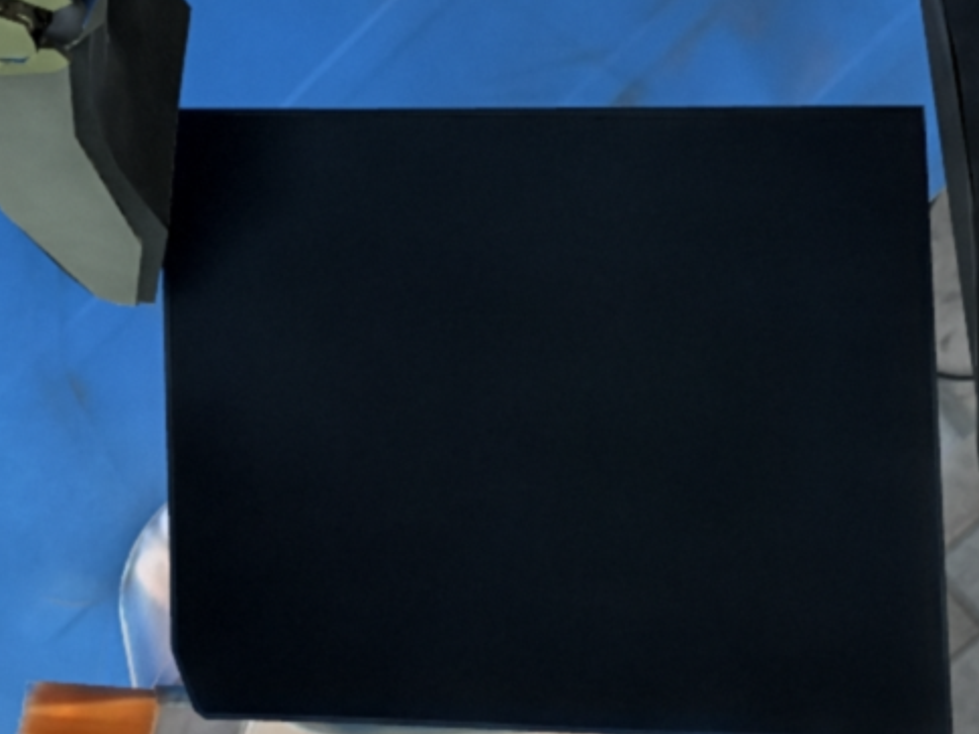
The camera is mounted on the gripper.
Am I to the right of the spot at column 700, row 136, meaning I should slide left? no
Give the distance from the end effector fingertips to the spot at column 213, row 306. 1.4 in
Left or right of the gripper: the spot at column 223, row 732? left
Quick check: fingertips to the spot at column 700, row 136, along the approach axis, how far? 1.0 in
